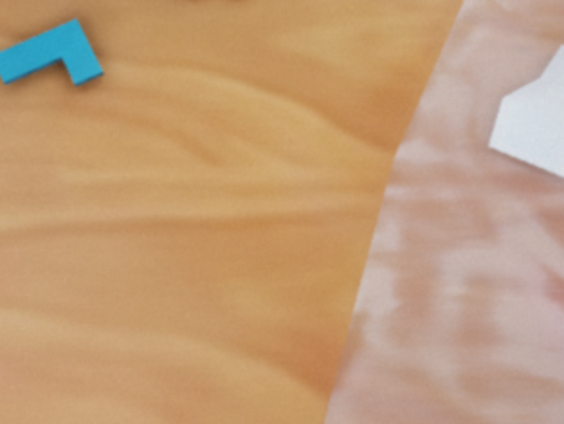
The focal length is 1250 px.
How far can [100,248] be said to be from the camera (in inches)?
23.52

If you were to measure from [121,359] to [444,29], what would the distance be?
0.228 meters

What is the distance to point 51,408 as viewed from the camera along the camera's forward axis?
579 mm

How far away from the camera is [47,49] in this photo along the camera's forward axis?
61.3 centimetres

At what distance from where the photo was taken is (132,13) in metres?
0.625

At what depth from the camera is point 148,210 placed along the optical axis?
603 millimetres

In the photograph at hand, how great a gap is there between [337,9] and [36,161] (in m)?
0.166

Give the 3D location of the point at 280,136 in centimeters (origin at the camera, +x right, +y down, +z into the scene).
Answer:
(-0.1, -3.7, 61.5)

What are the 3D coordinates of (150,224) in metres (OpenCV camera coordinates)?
(-0.063, 0.006, 0.601)

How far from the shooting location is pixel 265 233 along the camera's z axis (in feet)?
1.979

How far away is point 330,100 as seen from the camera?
62.0 centimetres

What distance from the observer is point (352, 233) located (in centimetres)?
60.5

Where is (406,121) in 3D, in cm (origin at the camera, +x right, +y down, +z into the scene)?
(6.1, -4.4, 62.0)

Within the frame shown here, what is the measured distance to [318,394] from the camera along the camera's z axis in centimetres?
58.7
